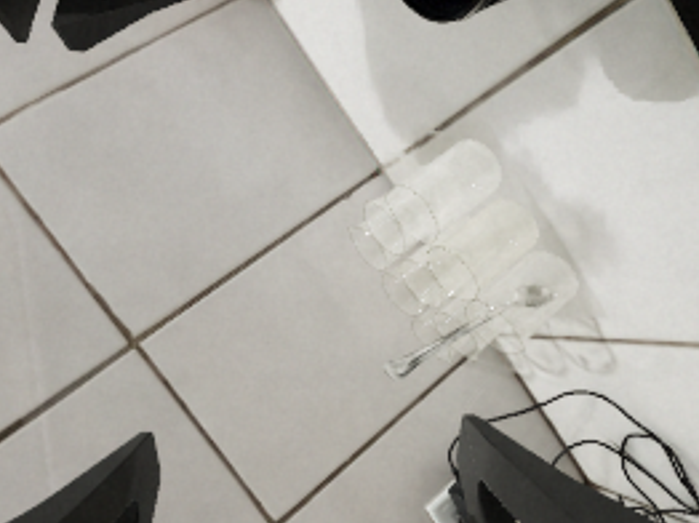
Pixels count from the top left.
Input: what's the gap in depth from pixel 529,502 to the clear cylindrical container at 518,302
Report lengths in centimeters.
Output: approx. 27.0 centimeters
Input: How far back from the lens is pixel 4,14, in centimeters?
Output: approx. 22.7 centimeters
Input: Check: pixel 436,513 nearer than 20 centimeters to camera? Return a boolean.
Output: false
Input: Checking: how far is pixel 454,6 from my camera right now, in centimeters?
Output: approx. 20.8 centimeters
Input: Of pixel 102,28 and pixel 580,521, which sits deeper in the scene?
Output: pixel 102,28
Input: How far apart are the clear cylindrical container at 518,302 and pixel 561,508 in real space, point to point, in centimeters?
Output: approx. 29.1 centimeters
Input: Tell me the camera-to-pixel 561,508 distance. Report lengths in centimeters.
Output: approx. 7.1 centimeters
